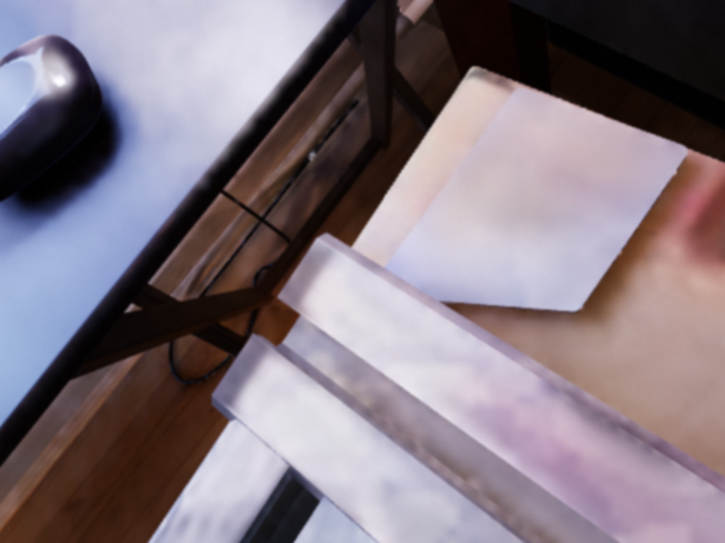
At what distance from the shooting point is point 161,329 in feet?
1.635

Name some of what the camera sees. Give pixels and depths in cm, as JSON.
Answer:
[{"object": "thin flat rectangular sheet", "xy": [543, 246], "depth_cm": 14.0}]

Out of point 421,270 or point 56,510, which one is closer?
point 421,270

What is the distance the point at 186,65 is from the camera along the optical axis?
285mm

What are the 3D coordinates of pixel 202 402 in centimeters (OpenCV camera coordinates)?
(-26.7, 21.9, 98.7)

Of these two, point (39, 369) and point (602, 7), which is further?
point (602, 7)

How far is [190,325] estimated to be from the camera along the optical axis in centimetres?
56.2

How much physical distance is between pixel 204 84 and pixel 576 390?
0.794 ft

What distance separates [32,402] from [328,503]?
8.71 inches

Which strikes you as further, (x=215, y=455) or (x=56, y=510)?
(x=56, y=510)

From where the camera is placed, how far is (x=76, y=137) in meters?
0.280

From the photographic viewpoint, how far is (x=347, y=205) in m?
0.988

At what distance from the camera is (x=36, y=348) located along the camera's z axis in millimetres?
270

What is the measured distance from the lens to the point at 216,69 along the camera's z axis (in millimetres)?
277

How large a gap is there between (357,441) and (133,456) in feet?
3.363

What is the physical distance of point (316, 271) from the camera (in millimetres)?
111

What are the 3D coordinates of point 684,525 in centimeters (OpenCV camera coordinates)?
(4.5, 3.5, 8.1)
